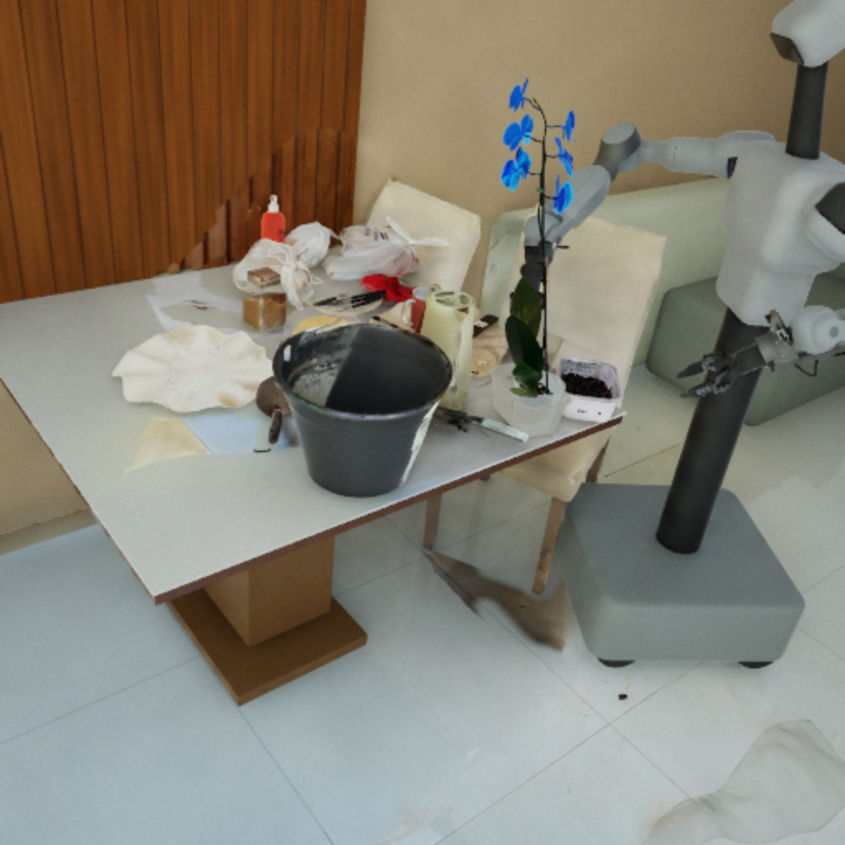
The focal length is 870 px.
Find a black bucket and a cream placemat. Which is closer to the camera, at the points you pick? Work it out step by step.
Black bucket: at (355, 408), depth ≈ 182.2 cm
Cream placemat: at (213, 360), depth ≈ 206.1 cm
Comparison: 182.2 < 206.1
Answer: black bucket
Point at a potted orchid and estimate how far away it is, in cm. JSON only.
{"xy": [519, 344], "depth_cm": 176.2}
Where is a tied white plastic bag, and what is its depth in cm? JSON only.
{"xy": [385, 258], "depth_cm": 247.3}
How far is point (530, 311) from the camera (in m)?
1.894
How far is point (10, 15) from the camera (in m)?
1.917
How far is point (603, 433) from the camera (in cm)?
263.1
